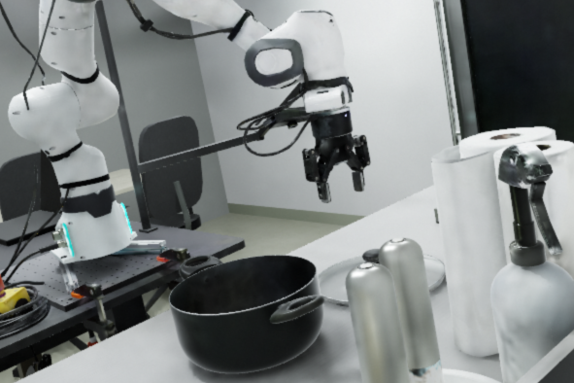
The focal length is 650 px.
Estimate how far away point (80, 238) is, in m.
1.417
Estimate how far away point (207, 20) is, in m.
1.250
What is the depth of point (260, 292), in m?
1.171
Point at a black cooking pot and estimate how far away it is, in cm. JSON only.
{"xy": [227, 331], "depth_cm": 93.3}
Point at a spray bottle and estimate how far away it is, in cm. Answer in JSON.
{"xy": [531, 313], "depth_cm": 72.0}
